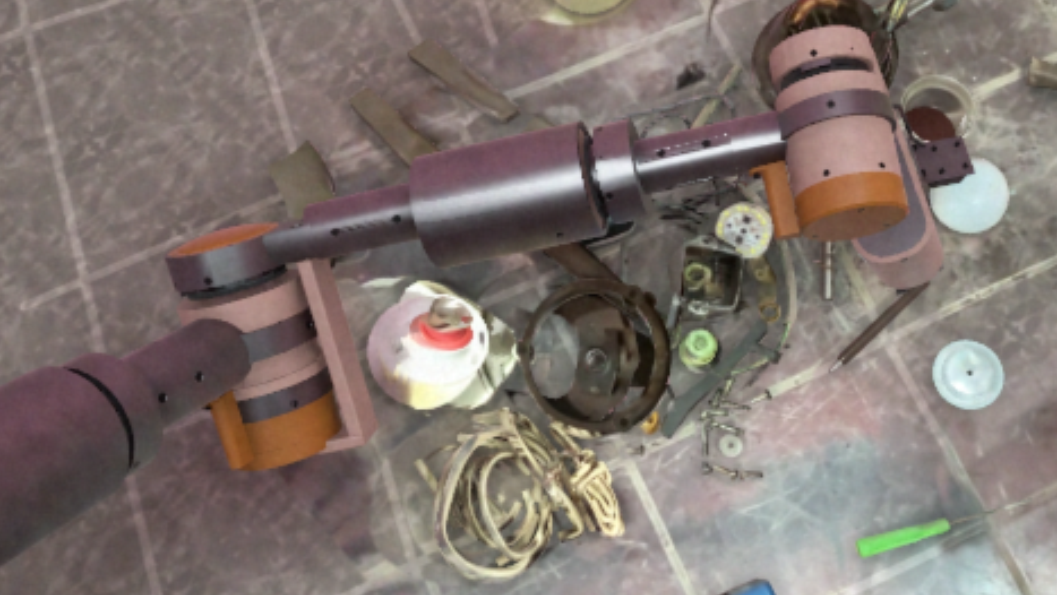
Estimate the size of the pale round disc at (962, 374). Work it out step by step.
Real size ≈ 4.9 cm
Edges: (933, 374), (1002, 374)
Size in pixels = 1002 − 933 = 69 px
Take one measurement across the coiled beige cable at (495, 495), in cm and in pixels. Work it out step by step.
Real size ≈ 10.2 cm
Edges: (434, 535), (565, 450)
Size in pixels = √((565 − 434)² + (535 − 450)²) = 156 px
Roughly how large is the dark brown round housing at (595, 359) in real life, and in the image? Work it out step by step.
Real size ≈ 11.3 cm
Edges: (569, 283), (623, 436)
Size in pixels = √((623 − 569)² + (436 − 283)²) = 162 px
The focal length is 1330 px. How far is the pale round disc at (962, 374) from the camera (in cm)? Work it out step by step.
Depth = focal length × real size / size in pixels = 1330 × 4.9 / 69 = 94.4 cm
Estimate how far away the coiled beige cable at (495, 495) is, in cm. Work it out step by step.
Depth = focal length × real size / size in pixels = 1330 × 10.2 / 156 = 87.0 cm
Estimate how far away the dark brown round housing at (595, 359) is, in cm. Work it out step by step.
Depth = focal length × real size / size in pixels = 1330 × 11.3 / 162 = 92.8 cm
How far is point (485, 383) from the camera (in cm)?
94.0
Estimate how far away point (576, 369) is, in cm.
93.1
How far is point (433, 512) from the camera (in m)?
0.89
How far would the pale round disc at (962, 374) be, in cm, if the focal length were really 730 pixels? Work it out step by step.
Depth = focal length × real size / size in pixels = 730 × 4.9 / 69 = 51.8 cm
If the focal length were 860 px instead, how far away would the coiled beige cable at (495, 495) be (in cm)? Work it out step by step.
Depth = focal length × real size / size in pixels = 860 × 10.2 / 156 = 56.2 cm
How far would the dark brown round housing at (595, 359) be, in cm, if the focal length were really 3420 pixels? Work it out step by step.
Depth = focal length × real size / size in pixels = 3420 × 11.3 / 162 = 238.6 cm
